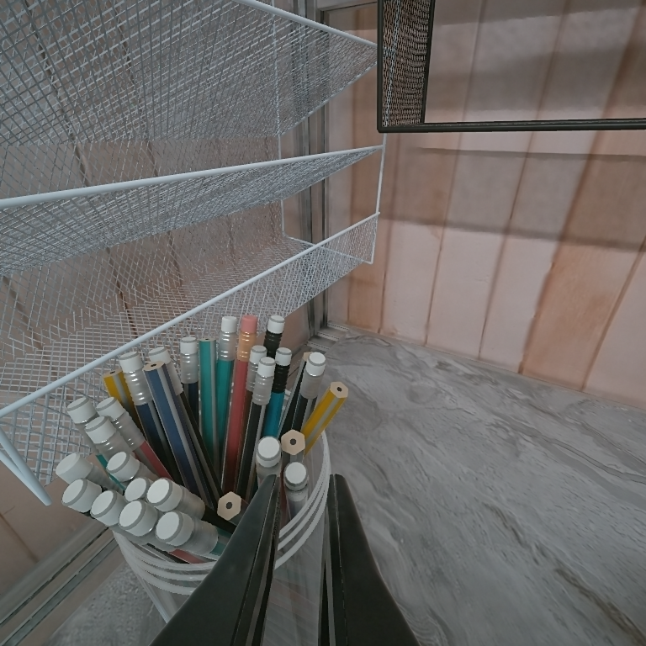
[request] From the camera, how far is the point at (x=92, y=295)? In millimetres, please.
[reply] 274 millimetres
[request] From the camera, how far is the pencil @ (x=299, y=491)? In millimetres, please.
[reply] 103 millimetres
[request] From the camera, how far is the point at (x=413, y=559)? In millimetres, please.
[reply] 236 millimetres
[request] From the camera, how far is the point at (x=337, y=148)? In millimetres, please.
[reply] 428 millimetres
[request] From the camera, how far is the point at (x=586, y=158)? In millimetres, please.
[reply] 323 millimetres
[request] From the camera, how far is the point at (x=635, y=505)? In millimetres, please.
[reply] 265 millimetres
